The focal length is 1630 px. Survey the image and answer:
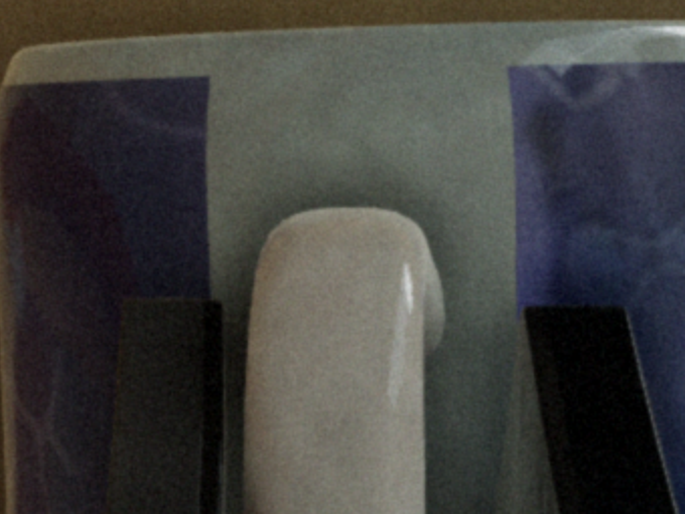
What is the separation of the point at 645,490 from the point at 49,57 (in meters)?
0.067

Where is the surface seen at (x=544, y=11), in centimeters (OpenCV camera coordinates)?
(2.4, -3.0, 19.9)

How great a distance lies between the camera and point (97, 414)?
13.4cm

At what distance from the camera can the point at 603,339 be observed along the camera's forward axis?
0.107m

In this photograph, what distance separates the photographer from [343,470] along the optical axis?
0.094 m

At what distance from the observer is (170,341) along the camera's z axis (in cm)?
10.5

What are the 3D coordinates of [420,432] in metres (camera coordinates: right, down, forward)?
(0.005, 0.010, 0.096)

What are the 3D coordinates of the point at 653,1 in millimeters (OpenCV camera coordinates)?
(38, -31, 199)

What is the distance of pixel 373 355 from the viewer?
96 millimetres

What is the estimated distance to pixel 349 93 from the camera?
12.4 centimetres

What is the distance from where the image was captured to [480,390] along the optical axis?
0.126 metres

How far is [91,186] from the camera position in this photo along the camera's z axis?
0.132 metres

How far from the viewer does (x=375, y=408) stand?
9.5 centimetres

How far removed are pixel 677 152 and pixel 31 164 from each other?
54mm
